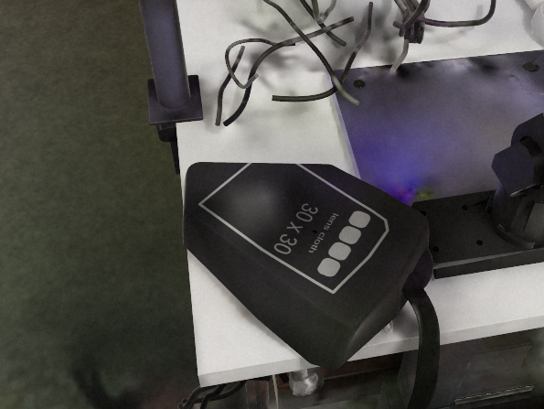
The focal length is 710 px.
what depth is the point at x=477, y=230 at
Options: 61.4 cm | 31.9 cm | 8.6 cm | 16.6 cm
61.4 cm
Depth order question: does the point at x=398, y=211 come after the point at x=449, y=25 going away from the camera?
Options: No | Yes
No
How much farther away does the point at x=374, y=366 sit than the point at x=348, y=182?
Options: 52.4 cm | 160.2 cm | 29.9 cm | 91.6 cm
52.4 cm
